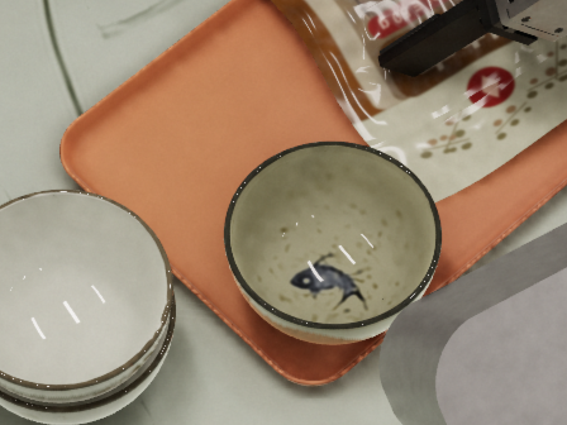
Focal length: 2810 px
Along the viewing direction, how far away is the grey green bowl at (341, 215) in meters?
=> 1.53
Is it more than 3 m from the camera to pixel (53, 388)? (yes/no)
=> no
Given 2 m, is the brown-rimmed white bowl at (39, 302) nearer the camera than that? (yes/no)
=> yes
How far from the camera would you say pixel (329, 153) is in meters?
=> 1.51
Depth reading at pixel (530, 3) in meters?
=> 1.47
Tell me how far into the scene pixel (342, 168) sits, measured from the camera. (in meters)
=> 1.51
